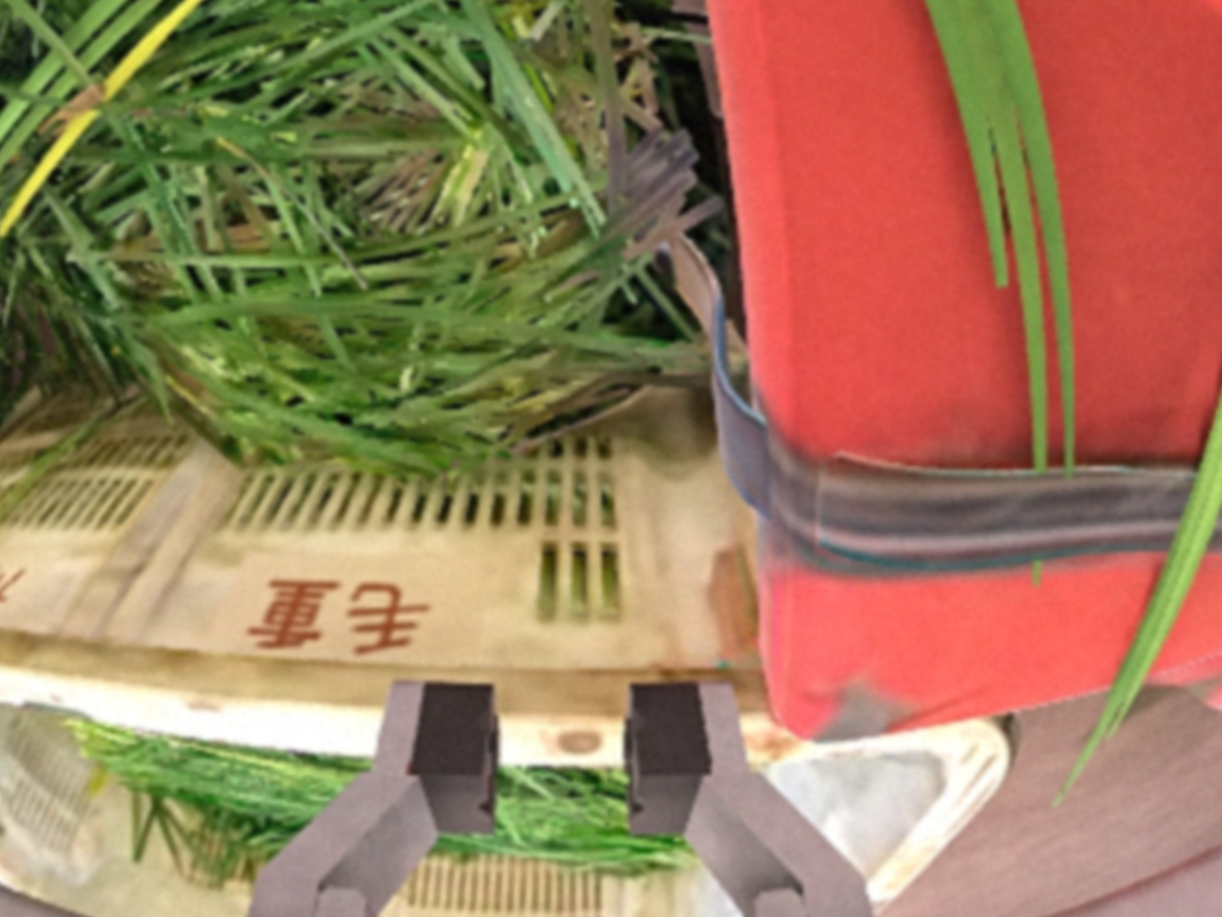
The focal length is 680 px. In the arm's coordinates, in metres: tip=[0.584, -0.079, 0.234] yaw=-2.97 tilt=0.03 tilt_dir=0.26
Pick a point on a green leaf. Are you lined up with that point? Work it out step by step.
Green leaf: pixel (143, 1)
Where the gripper would land: (579, 299)
Error right in the image ~ -0.134 m
Error up in the image ~ 0.124 m
Image right, in the arm's axes = (cos(yaw), sin(yaw)) = (cos(-2.97), sin(-2.97)) = (-0.985, -0.171)
Image up, in the arm's axes = (-sin(yaw), cos(yaw)) = (0.171, -0.985)
Move = error right * image right + error up * image up = -0.134 * (-0.985, -0.171) + 0.124 * (0.171, -0.985) = (0.153, -0.099) m
New position = tip + move = (0.584, -0.079) + (0.153, -0.099) = (0.737, -0.178) m
Length of the move = sqrt(0.153**2 + (-0.099)**2) = 0.182 m
Lined up (within 0.02 m)? 0.182 >= 0.02, so no
